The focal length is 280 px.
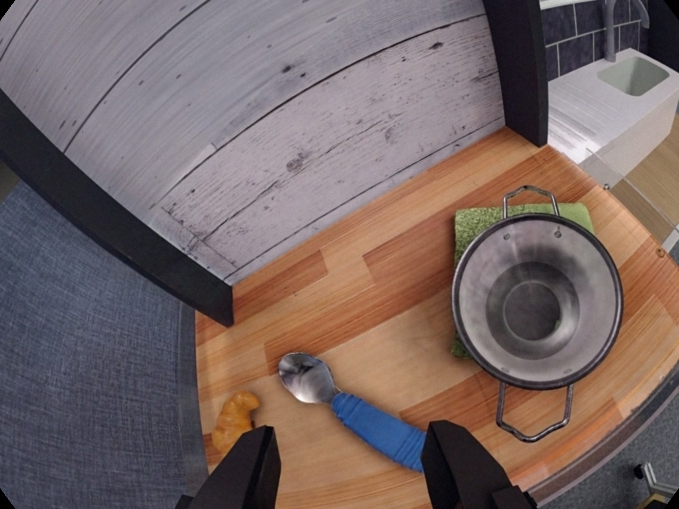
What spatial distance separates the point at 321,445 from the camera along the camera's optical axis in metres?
0.158

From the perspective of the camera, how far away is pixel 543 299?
0.136 m

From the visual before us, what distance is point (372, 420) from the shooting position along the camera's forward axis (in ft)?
0.462

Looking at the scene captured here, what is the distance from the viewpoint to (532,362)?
11.8cm

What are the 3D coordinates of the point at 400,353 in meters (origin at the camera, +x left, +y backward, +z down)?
(-0.039, -0.171, 0.064)

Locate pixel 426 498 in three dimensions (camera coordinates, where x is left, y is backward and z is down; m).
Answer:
(-0.049, -0.114, 0.138)

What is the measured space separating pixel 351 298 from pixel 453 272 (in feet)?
0.251

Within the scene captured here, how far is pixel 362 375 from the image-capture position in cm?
17.5

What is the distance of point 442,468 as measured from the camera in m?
0.062

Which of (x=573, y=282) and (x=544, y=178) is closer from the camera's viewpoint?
(x=573, y=282)

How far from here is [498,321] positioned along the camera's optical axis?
5.63 inches

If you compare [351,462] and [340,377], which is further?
[340,377]

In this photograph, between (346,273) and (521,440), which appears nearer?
(521,440)

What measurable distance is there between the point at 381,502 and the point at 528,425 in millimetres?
95

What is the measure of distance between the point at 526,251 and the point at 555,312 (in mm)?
42

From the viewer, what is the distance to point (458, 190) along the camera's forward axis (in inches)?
8.55

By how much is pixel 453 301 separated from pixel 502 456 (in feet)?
0.312
